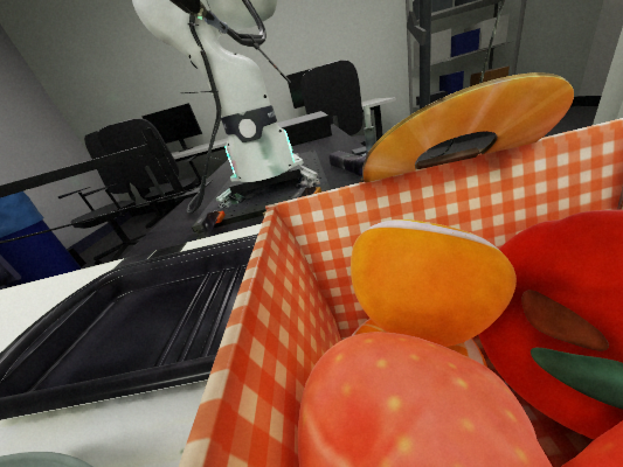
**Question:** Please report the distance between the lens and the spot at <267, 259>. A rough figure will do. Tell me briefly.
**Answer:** It's about 3 inches away.

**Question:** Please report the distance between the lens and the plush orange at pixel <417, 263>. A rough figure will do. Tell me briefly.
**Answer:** It's about 3 inches away.

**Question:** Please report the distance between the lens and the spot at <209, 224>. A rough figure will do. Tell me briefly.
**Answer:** It's about 18 inches away.

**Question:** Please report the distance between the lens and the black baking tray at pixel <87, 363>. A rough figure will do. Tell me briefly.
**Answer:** It's about 8 inches away.

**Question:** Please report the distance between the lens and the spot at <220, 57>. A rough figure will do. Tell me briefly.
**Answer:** It's about 18 inches away.

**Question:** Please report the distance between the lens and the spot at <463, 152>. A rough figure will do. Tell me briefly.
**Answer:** It's about 4 inches away.

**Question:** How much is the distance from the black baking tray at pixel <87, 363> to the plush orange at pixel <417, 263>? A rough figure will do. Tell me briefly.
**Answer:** They're about 10 inches apart.

